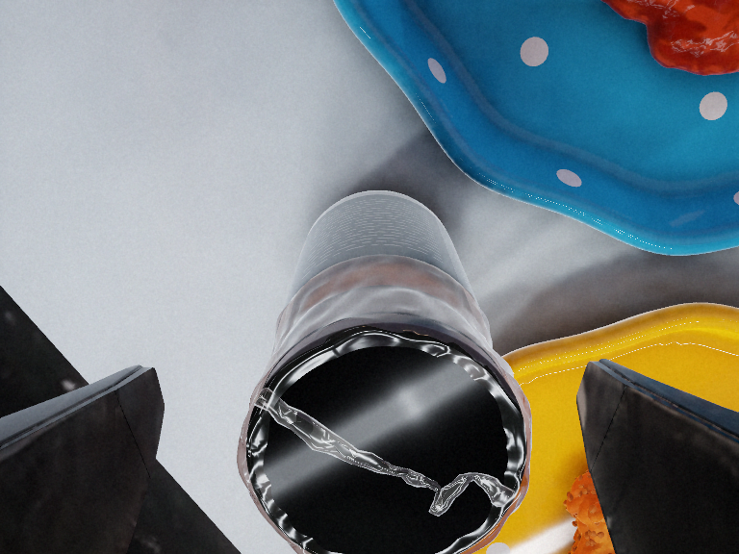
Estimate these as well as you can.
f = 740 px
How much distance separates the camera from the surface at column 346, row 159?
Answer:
about 19.7 centimeters
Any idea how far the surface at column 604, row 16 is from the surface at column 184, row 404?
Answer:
about 15.5 centimeters
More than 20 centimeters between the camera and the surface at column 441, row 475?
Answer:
no
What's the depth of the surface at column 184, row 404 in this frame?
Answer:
about 21.8 centimeters
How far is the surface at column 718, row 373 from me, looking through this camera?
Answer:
about 20.6 centimeters
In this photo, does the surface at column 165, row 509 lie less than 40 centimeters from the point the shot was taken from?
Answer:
yes
